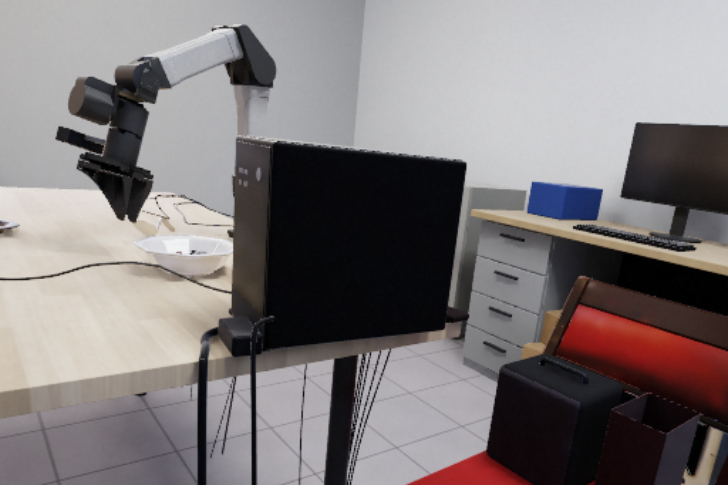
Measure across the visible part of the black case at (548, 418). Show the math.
Real span ~ 22.9 cm
Opposite edges: (529, 480), (567, 361)
Span in pixels = sqrt((567 - 529)**2 + (480 - 361)**2) = 125 px
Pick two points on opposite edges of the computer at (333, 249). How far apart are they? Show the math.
Real span ~ 30.3 cm
Opposite edges: (233, 239), (453, 263)
Span in pixels = sqrt((453 - 233)**2 + (263 - 239)**2) = 221 px
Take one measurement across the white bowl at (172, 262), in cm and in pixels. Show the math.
Real span ~ 14.0 cm
Opposite edges: (146, 255), (229, 255)
Span in pixels = 229 - 146 = 83 px
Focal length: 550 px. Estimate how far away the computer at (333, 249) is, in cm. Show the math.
Distance = focal length * real span / span in pixels = 550 * 30.3 / 221 = 75.4 cm
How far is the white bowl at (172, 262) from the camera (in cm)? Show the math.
Distance = focal length * real span / span in pixels = 550 * 14.0 / 83 = 92.8 cm
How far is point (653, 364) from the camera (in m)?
1.024
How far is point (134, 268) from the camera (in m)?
0.974
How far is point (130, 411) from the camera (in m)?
1.940
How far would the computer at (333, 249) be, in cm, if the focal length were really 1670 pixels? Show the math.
Distance = focal length * real span / span in pixels = 1670 * 30.3 / 221 = 229.0 cm
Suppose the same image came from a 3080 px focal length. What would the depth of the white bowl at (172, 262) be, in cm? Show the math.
Distance = focal length * real span / span in pixels = 3080 * 14.0 / 83 = 519.5 cm
